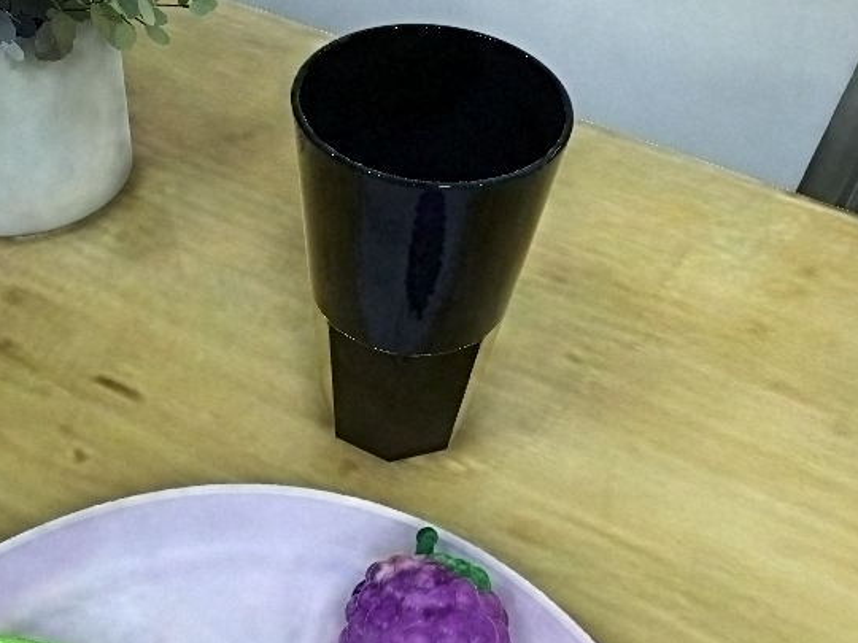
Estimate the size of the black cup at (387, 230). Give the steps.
True size: about 12.6 cm
Edge pixels: (325, 403), (460, 28)
Apparent size = sqrt((460 - 325)^2 + (403 - 28)^2) = 399 px
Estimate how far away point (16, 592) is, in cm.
27.1
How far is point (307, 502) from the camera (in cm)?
28.5
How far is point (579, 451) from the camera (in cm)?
32.9
